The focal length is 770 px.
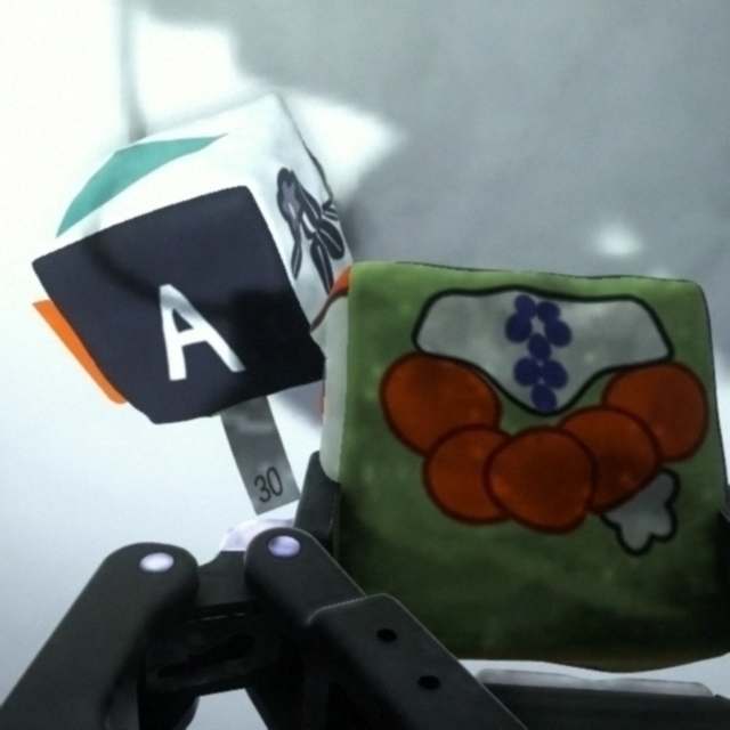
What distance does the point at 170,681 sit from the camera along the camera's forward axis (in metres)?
0.112

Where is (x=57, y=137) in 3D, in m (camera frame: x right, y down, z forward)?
(-0.118, -0.087, 0.294)

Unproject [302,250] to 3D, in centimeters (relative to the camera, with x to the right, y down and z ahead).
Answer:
(-2.0, -3.8, 25.2)

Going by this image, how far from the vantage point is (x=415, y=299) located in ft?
0.510

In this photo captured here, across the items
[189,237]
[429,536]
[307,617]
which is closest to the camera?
[307,617]

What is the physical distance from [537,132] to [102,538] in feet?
1.064

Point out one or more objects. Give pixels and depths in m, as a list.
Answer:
- square plush toy (565, 441): 0.145 m

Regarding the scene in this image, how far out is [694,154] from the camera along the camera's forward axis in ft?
0.959

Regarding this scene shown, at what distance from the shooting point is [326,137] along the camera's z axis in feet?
0.957

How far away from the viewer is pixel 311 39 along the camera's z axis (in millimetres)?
270

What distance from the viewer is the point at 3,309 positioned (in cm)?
34.4

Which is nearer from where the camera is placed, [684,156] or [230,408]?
[230,408]

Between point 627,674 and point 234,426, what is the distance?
0.379 m

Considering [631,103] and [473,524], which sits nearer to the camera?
[473,524]

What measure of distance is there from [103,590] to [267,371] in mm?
154

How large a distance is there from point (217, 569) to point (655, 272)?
0.853 feet

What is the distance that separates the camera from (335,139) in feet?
0.958

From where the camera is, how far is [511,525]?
5.48 inches
